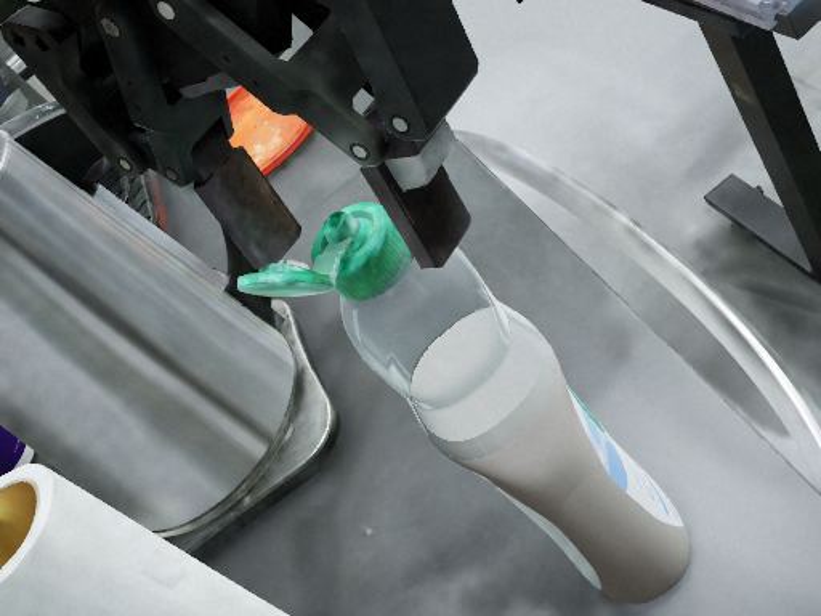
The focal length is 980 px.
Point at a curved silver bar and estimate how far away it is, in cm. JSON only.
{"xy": [549, 185], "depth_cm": 74.8}
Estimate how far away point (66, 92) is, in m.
0.295
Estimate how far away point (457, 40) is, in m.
0.233
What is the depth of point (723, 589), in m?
0.404
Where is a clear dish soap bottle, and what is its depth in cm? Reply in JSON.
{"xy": [414, 345], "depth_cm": 30.6}
